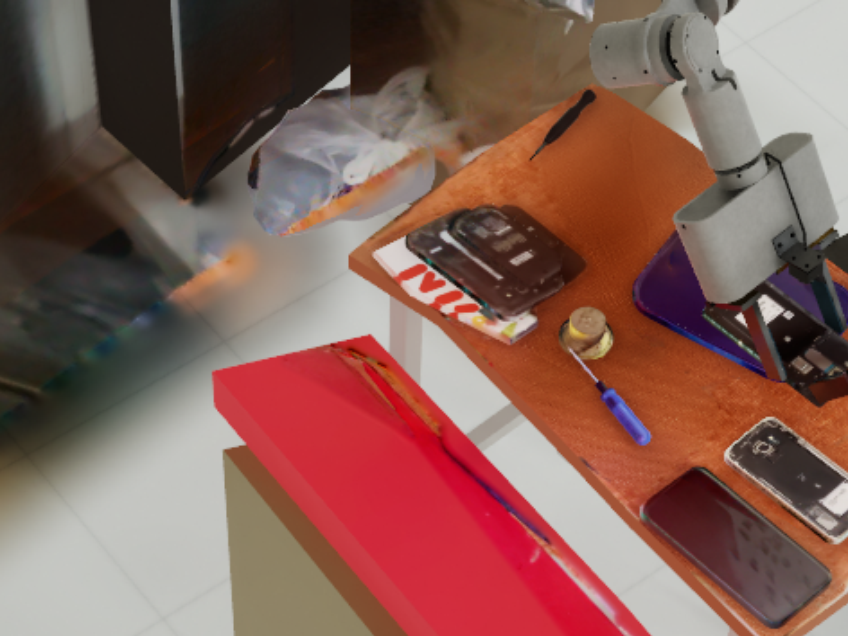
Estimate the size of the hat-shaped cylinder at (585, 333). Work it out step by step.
Physical size ≈ 5.2 cm
Edges: (559, 333), (612, 333)
Size in the image = 612 - 559 = 53 px
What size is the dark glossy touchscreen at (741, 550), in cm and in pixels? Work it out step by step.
Physical size ≈ 17.5 cm
Edges: (666, 486), (806, 605)
Size in the image = sqrt((806 - 666)^2 + (605 - 486)^2) = 184 px
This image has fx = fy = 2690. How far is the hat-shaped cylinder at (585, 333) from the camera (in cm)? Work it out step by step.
Distance = focal length * physical size / size in the image = 2690 * 5.2 / 53 = 263.9 cm
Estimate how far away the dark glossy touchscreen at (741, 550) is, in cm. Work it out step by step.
Distance = focal length * physical size / size in the image = 2690 * 17.5 / 184 = 255.8 cm
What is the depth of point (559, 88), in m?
3.30
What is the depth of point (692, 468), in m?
2.52
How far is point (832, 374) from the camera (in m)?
2.51
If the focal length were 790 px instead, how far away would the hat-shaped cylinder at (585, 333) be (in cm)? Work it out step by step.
Distance = focal length * physical size / size in the image = 790 * 5.2 / 53 = 77.5 cm
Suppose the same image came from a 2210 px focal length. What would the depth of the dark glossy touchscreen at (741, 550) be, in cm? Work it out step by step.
Distance = focal length * physical size / size in the image = 2210 * 17.5 / 184 = 210.2 cm
